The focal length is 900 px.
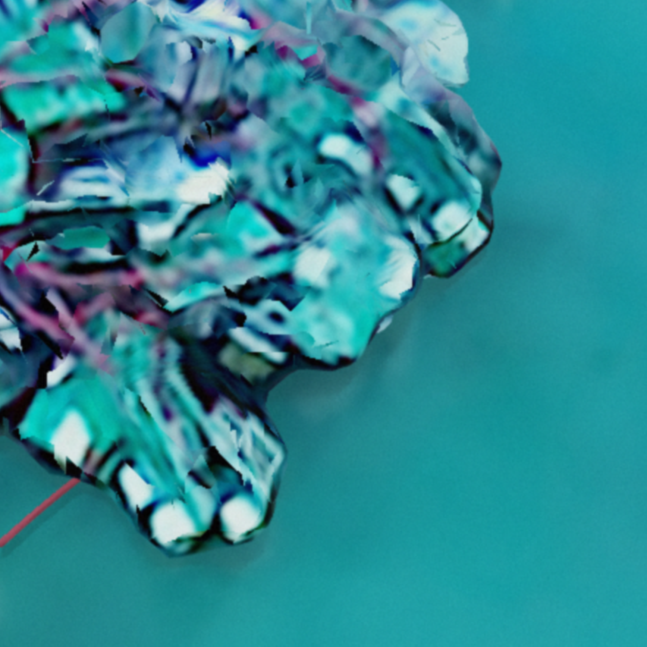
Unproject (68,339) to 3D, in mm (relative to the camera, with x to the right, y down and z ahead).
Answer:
(-50, 3, 171)

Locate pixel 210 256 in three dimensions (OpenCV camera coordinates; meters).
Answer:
(-0.023, -0.013, 0.179)

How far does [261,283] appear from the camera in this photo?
178 millimetres

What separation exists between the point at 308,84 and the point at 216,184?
0.102 feet

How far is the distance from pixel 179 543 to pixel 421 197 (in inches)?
3.48

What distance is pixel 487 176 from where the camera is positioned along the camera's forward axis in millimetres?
215

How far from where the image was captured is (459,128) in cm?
20.6

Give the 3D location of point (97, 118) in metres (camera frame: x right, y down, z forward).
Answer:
(-0.044, -0.040, 0.174)

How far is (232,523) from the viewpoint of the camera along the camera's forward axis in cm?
16.0

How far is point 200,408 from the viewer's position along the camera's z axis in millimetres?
160

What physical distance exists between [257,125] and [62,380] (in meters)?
0.074

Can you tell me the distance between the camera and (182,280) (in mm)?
173

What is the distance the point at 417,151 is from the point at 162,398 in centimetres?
7.4

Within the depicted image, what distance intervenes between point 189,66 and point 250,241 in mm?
37

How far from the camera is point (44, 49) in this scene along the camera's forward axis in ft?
0.555

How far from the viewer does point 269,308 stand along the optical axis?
180 mm

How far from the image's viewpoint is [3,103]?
0.162 metres

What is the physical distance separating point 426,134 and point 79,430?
0.092 m
